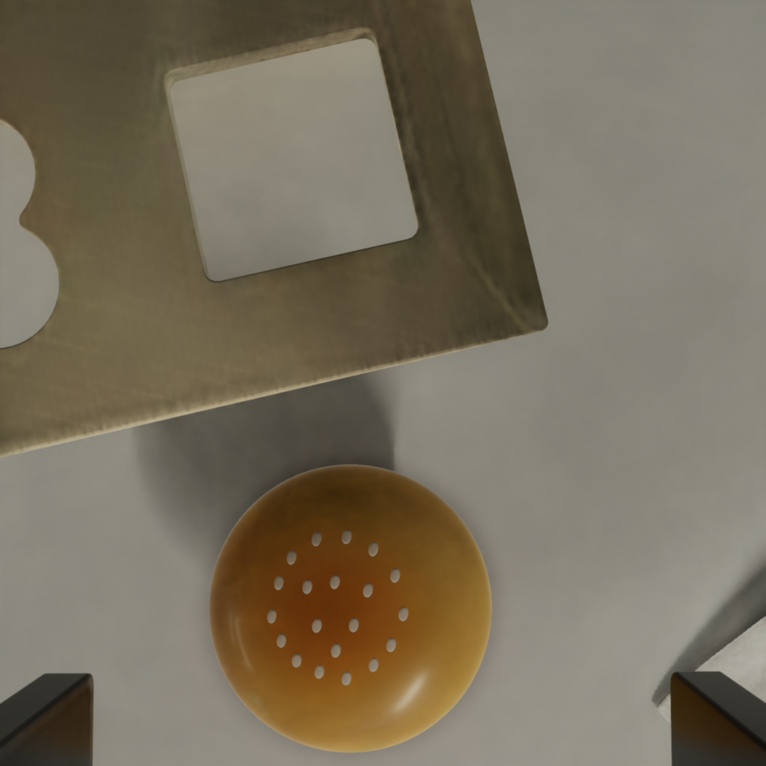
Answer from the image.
**Question:** How much up-down offset separates the surface at (334,450) from the TCP's approach line in the tool frame?
**Answer:** Estimate: 0.041 m up.

**Question:** How much up-down offset separates the surface at (687,446) from the TCP's approach line in the tool frame?
**Answer:** Estimate: 0.042 m up.

**Question:** How much up-down offset separates the surface at (240,231) from the TCP's approach line in the tool frame?
**Answer:** Estimate: 0.108 m up.

**Question:** Horizontally speaking, is the surface at (240,231) right of the tool tip? Write 1 for yes and 0 for no.
**Answer:** 0

**Question:** Tell me the sideways offset of the surface at (687,446) relative to the end effector.
**Answer:** 0.091 m to the right or so.

**Question:** How much further along its pointing direction must the tool tip go to reach the level of the surface at (334,450)?
**Answer:** Still 0.122 m.

